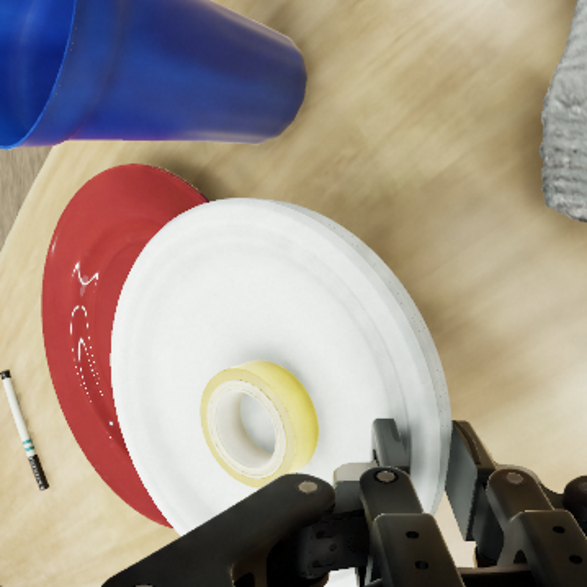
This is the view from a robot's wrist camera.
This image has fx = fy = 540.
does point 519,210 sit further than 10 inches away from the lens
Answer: no
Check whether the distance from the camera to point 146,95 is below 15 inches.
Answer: yes
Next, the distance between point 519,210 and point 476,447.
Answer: approximately 4.9 inches
